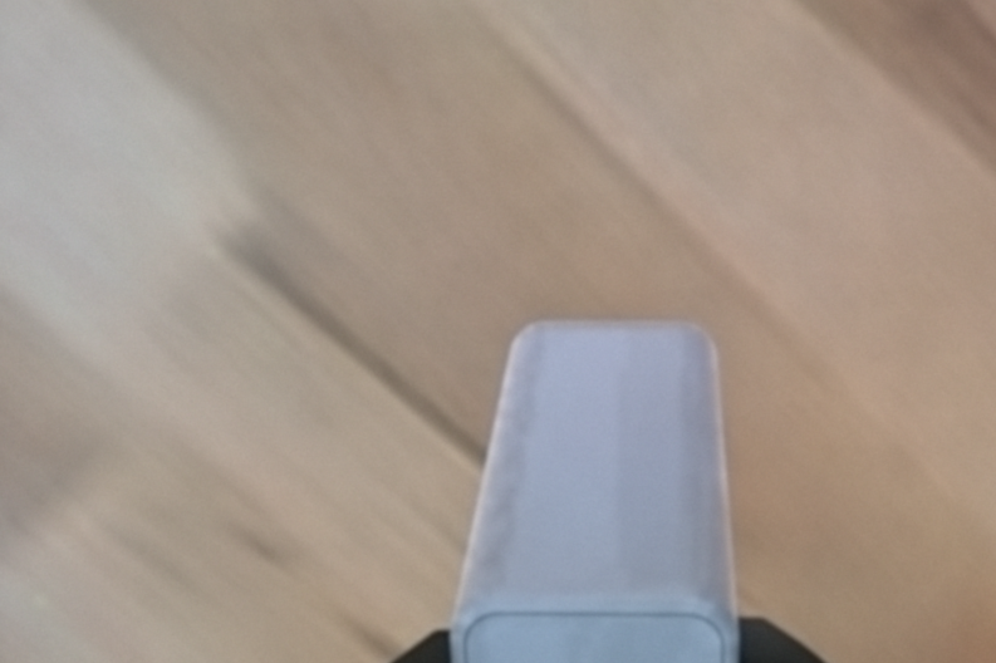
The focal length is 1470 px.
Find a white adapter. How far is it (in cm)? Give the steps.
Location: (613, 628)
Edges: (461, 582), (734, 582)
Size in the image = 734 - 461 = 273 px
Real size ≈ 2.1 cm
Distance from the camera = focal length * real size / size in the image = 1470 * 2.1 / 273 = 11.3 cm
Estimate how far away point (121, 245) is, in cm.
23.4
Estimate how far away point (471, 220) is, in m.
0.232
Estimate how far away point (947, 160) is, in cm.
22.8
